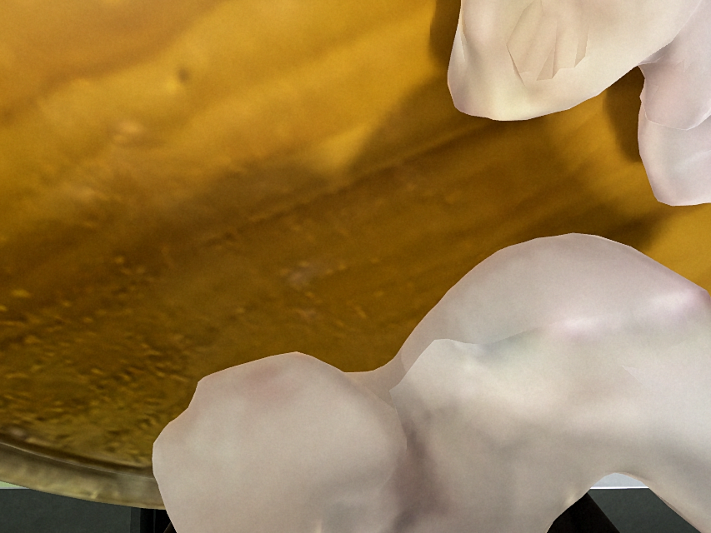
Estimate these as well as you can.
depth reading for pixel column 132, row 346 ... 15.8 cm.
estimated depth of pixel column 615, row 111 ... 14.8 cm.
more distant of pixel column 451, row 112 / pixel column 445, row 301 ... Pixel column 451, row 112.
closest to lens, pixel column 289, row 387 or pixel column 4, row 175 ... Pixel column 289, row 387.
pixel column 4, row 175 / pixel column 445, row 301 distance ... 8.5 cm.
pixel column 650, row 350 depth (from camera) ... 8.3 cm.
